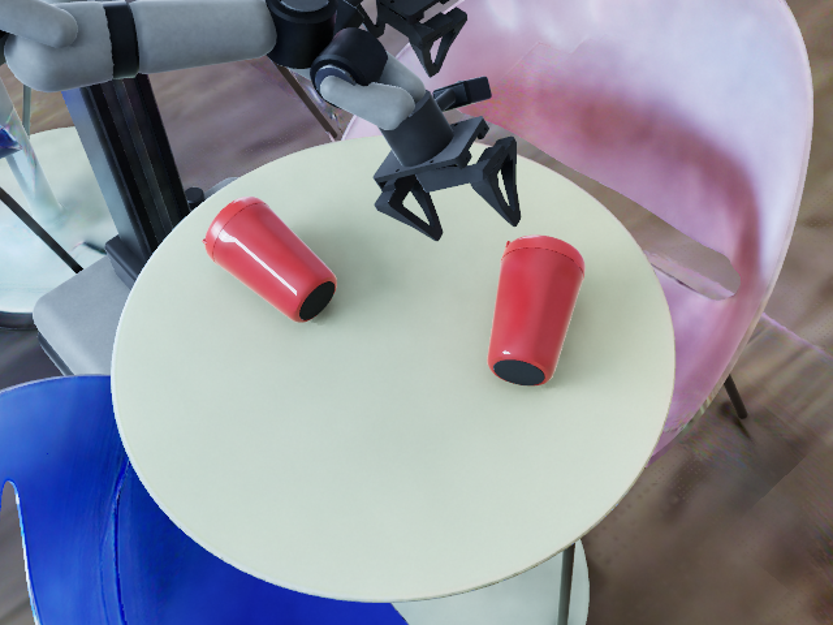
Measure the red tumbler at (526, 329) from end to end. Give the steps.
True size ~ 13.8 cm
Edges: (513, 383), (547, 250)
Apparent size = sqrt((547 - 513)**2 + (383 - 250)**2) = 137 px
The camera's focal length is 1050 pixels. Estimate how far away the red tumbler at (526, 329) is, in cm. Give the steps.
Distance from the camera = focal length * true size / apparent size = 1050 * 13.8 / 137 = 105.8 cm
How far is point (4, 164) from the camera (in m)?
2.308
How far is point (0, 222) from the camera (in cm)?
220.0
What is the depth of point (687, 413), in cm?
121.5
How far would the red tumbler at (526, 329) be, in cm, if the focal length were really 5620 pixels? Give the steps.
Distance from the camera = focal length * true size / apparent size = 5620 * 13.8 / 137 = 566.1 cm
